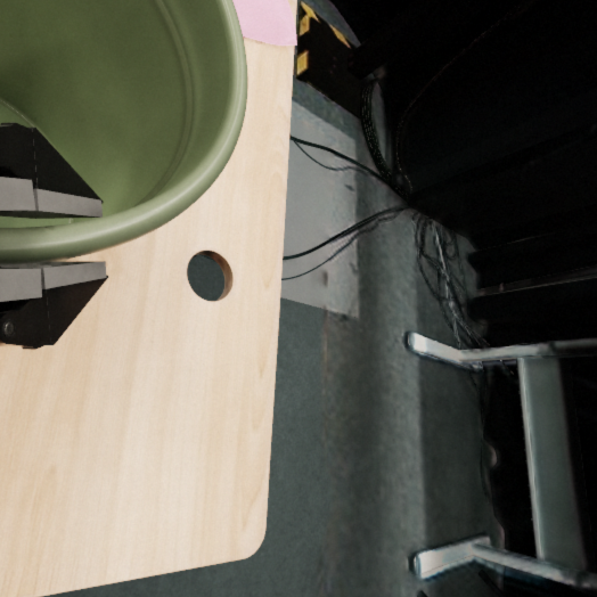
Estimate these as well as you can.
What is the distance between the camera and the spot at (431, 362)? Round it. The spot at (431, 362) sits about 1.7 m away.
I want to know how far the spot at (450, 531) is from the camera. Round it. 1.6 m, roughly.
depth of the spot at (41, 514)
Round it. About 0.3 m from the camera.
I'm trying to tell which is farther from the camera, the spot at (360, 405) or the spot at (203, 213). the spot at (360, 405)
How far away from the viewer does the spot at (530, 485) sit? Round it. Depth: 1.6 m.
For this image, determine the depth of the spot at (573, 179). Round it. It's about 1.5 m away.
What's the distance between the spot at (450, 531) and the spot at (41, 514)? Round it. It's about 1.7 m.
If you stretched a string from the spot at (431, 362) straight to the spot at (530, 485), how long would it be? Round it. I'd say 0.5 m.
